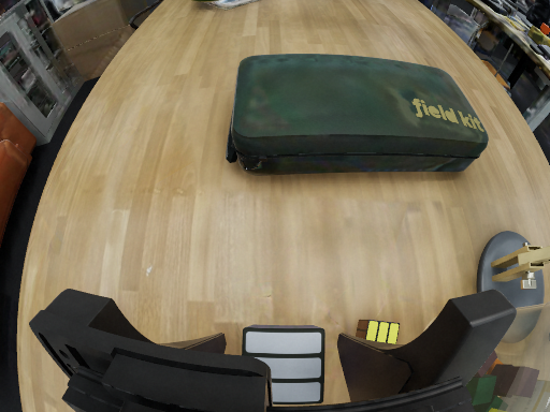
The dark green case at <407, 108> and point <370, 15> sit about 18.1 inches from each other.
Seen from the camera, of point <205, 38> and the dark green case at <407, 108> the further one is point <205, 38>.
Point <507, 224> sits 9.0 inches from the camera.
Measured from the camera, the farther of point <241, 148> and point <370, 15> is point <370, 15>.
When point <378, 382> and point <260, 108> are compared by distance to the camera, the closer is point <378, 382>.
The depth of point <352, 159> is 9.2 inches.
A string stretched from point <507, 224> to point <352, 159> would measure 9.5 inches.
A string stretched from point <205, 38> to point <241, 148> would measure 14.3 inches.
